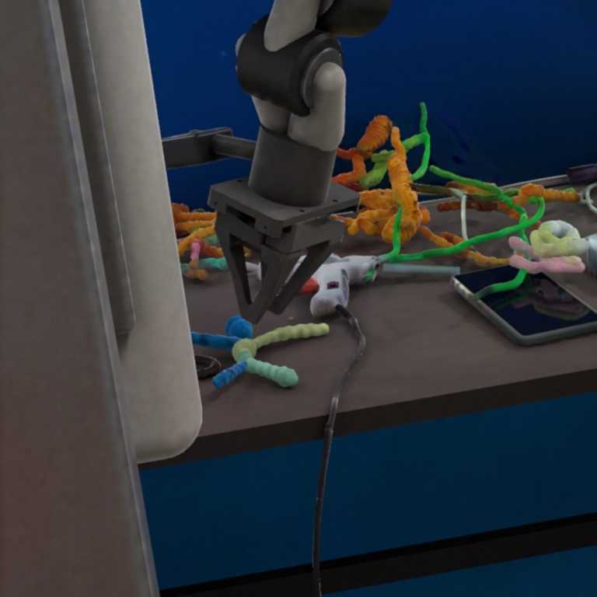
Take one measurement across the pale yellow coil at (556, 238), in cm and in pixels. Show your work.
True size ≈ 4.3 cm
Opposite edges: (530, 241), (579, 237)
Apparent size = √((579 − 530)² + (241 − 237)²) = 49 px
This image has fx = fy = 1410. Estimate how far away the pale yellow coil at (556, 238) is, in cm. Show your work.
Distance from the camera = focal length × true size / apparent size = 1410 × 4.3 / 49 = 123.7 cm
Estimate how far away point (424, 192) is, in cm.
132.7
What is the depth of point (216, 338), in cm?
111.6
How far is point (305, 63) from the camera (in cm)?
90.9
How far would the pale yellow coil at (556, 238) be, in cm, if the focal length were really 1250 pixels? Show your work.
Distance from the camera = focal length × true size / apparent size = 1250 × 4.3 / 49 = 109.7 cm
